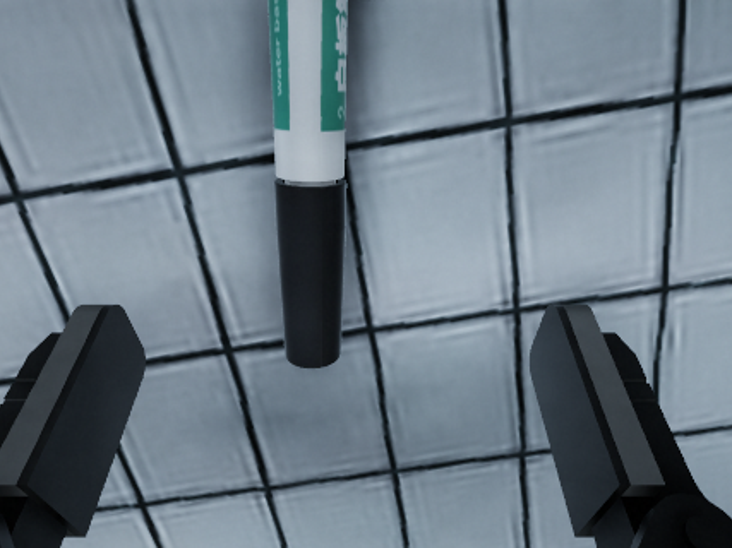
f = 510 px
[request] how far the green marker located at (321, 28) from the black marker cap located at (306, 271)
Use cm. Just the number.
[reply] 4.8
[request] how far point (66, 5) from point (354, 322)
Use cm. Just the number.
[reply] 9.4
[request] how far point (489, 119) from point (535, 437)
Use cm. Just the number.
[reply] 9.1
